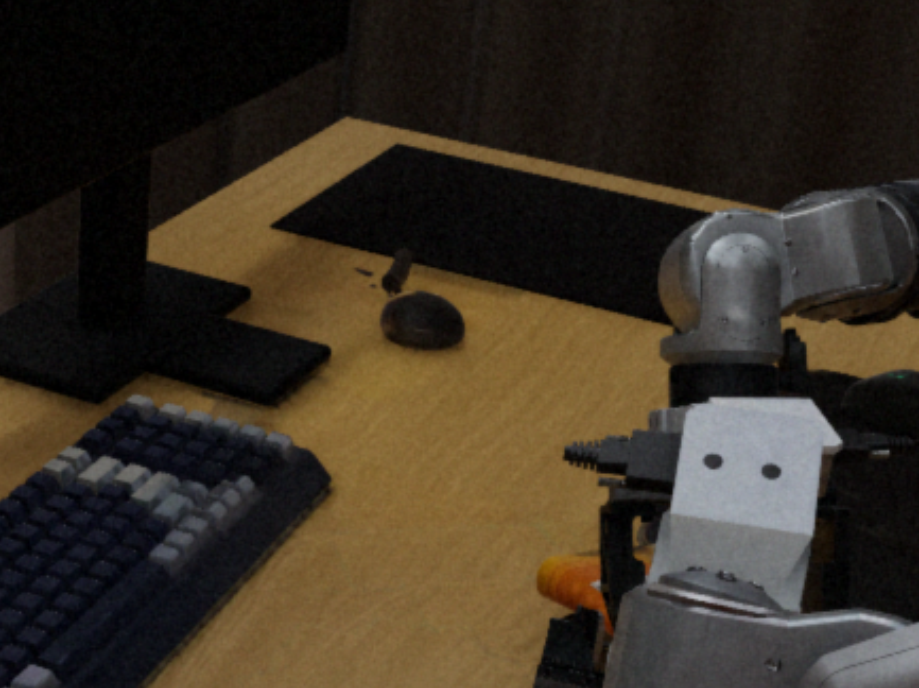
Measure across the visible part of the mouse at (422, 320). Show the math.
Physical size ≈ 6.3 cm
Edge pixels: (380, 320), (464, 320)
Apparent size = 464 - 380 = 84 px
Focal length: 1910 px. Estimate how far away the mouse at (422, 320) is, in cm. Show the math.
Depth = focal length * physical size / apparent size = 1910 * 6.3 / 84 = 143.2 cm
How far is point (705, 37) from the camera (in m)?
2.089
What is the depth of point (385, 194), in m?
1.709
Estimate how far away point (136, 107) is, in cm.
126.8
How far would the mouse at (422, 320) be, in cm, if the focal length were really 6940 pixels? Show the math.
Depth = focal length * physical size / apparent size = 6940 * 6.3 / 84 = 520.5 cm
